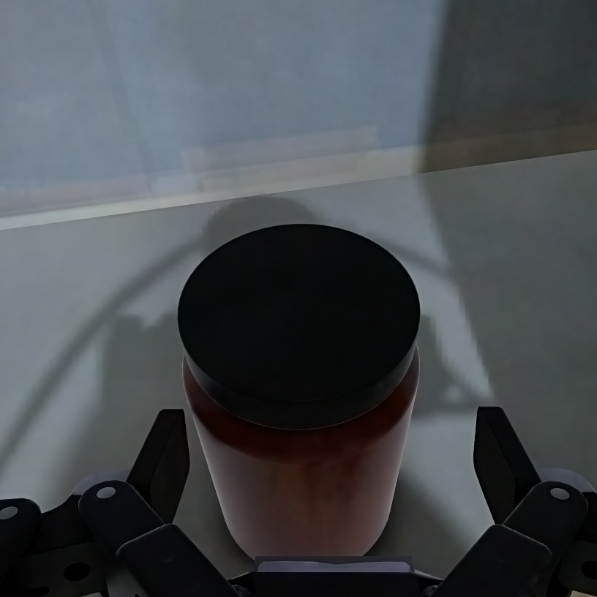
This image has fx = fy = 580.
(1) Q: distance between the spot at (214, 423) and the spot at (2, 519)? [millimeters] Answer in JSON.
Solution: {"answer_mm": 54}
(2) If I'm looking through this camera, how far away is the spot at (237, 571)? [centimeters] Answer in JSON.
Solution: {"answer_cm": 22.7}
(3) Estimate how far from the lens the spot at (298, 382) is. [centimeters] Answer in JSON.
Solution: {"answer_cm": 14.0}
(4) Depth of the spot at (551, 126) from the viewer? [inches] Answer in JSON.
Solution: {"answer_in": 15.8}
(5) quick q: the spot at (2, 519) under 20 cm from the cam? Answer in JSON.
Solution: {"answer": true}
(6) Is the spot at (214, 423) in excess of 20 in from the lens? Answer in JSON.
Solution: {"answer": false}
